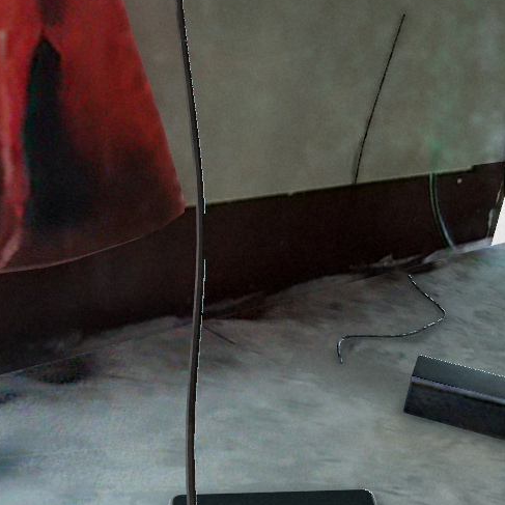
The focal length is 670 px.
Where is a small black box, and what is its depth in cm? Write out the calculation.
Position in the image: (464, 407)
Opposite edges: (459, 428), (475, 369)
Size in the image = sqrt((475 - 459)**2 + (428 - 369)**2) = 61 px
True size ~ 6.7 cm
Distance from the camera = focal length * true size / size in the image = 670 * 6.7 / 61 = 73.6 cm
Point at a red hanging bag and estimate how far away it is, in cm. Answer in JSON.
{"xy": [62, 140], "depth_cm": 57.3}
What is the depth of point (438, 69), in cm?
95.0
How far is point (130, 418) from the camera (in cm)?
65.9
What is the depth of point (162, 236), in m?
0.77
